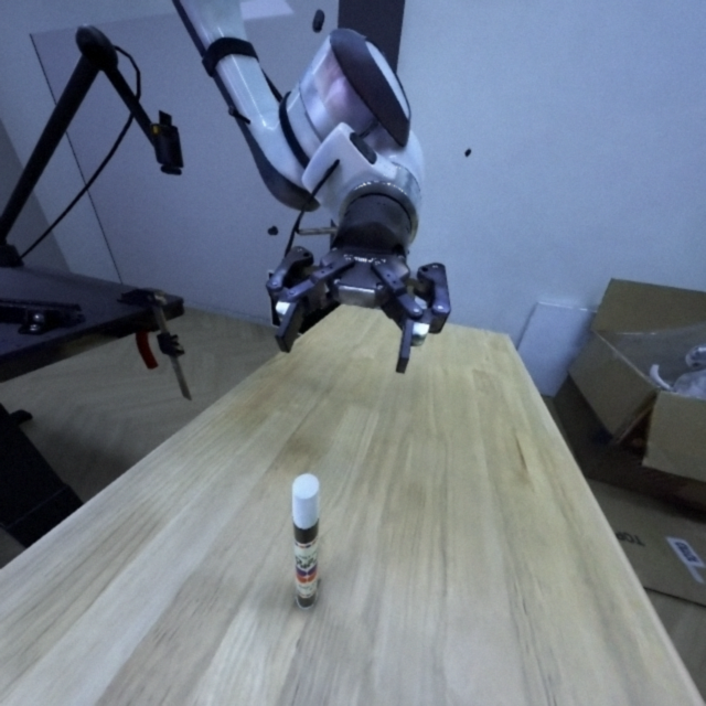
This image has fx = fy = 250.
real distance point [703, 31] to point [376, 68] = 1.754 meters
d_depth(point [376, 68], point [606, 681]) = 0.050 meters
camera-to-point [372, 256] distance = 0.229 meters
